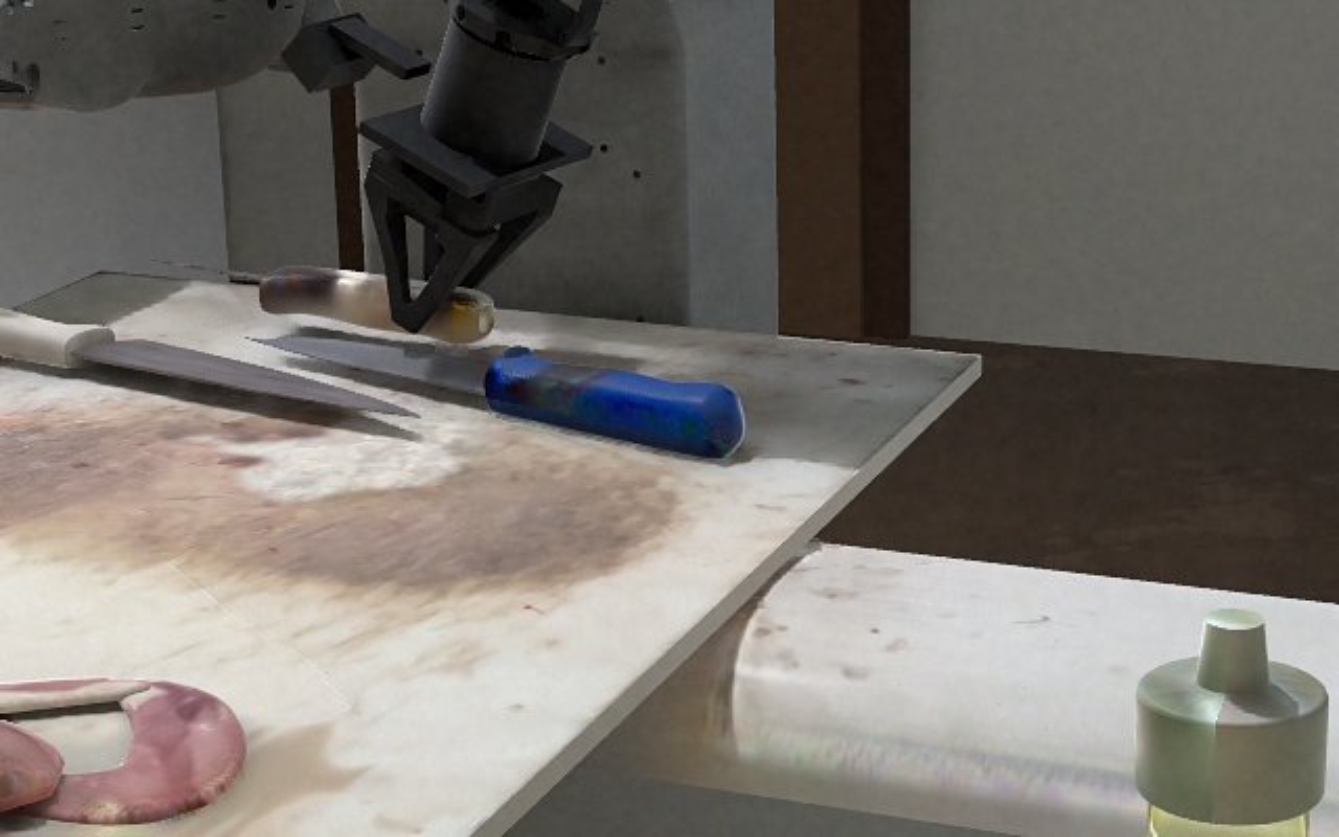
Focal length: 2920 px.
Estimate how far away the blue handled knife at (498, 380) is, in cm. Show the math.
Actual size ≈ 2.8 cm
Opposite edges: (493, 411), (504, 351)
Size in pixels = √((504 − 493)² + (411 − 351)²) = 61 px
Distance from the camera = focal length × actual size / size in pixels = 2920 × 2.8 / 61 = 134.0 cm
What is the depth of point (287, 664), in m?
1.033
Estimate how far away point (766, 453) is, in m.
1.262
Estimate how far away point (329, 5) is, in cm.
172.5
